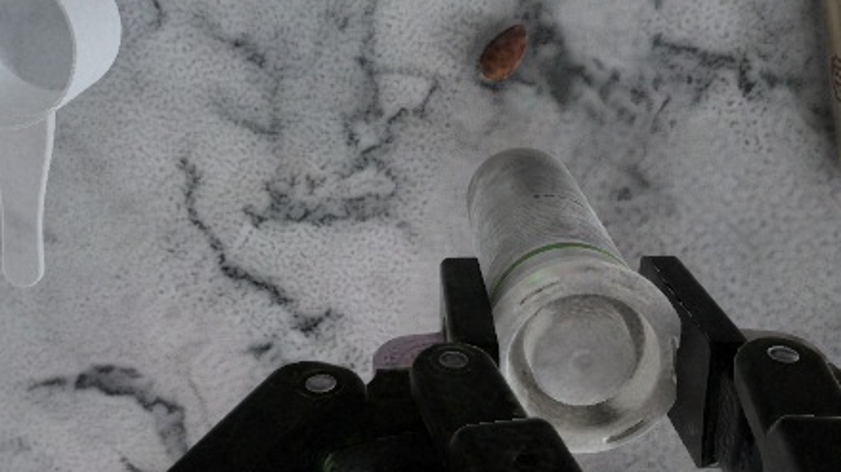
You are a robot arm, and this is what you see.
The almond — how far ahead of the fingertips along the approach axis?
About 12.5 centimetres, forward only.
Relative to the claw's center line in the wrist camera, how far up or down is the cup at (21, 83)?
Shift 1.8 centimetres up to line up.
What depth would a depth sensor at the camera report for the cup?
28.6 centimetres.
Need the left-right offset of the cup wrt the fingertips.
Looks like 15.1 centimetres to the left.
